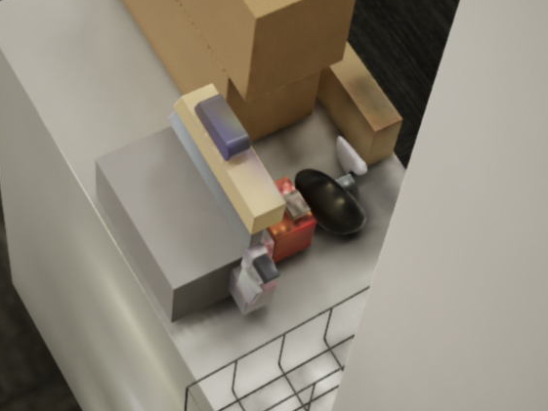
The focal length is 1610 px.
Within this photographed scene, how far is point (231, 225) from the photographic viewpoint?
7.683ft

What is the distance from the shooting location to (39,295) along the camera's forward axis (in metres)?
3.237

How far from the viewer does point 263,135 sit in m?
2.547

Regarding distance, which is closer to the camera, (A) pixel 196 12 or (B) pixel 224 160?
(B) pixel 224 160

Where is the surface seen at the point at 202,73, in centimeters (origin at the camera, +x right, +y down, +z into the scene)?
(-10.8, -19.9, 243.6)

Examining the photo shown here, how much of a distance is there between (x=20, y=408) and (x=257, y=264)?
4.111ft

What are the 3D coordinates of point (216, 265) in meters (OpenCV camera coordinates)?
(-0.083, 0.085, 2.307)

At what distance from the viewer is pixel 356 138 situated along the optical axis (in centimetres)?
252.6

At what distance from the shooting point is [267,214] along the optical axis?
2.176 metres

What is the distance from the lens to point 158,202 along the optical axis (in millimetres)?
2350

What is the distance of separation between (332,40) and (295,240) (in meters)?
0.311

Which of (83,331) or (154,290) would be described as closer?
(154,290)

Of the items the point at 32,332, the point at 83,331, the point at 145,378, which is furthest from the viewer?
the point at 32,332

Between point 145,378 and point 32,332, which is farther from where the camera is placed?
point 32,332

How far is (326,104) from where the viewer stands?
2.577m

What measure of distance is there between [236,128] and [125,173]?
0.866ft

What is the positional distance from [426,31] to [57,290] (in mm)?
1312

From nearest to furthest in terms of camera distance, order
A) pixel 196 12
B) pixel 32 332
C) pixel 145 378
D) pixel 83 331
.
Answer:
1. pixel 196 12
2. pixel 145 378
3. pixel 83 331
4. pixel 32 332

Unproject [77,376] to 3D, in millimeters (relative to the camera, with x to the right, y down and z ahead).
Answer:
(-394, 343, 3232)

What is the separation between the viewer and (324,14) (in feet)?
7.326

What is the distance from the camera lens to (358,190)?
2497mm

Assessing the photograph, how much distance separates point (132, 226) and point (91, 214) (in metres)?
0.176

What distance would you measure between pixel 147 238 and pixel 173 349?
0.183 m
